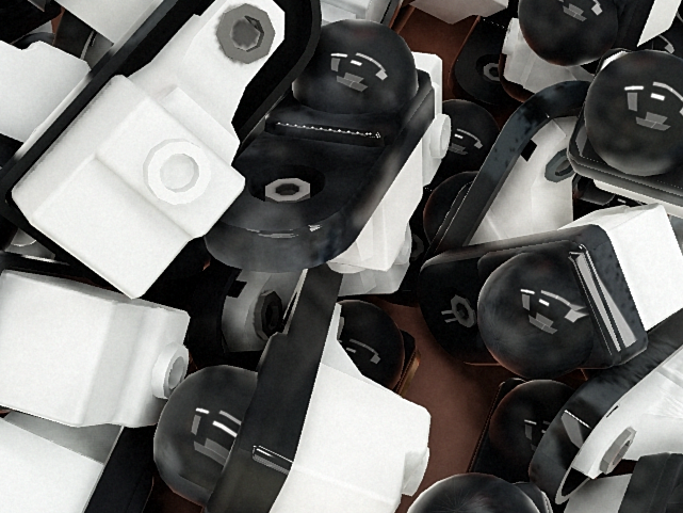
- More than 10 cm between the camera and point 564,67? (yes/no)
- Yes.
- How far does point 287,203 lie from the point of view of this shot?
- 14.1 cm.
- Point 251,62 is how far from the camera?
- 14.7 cm.
- How far does point 65,371 sit from point 34,57?
- 5.5 cm.
- Could you work out the distance between point 510,303 and point 564,67?
- 7.3 cm.
- Looking at this photo, what's the depth of point 34,57?
- 16.7 cm.
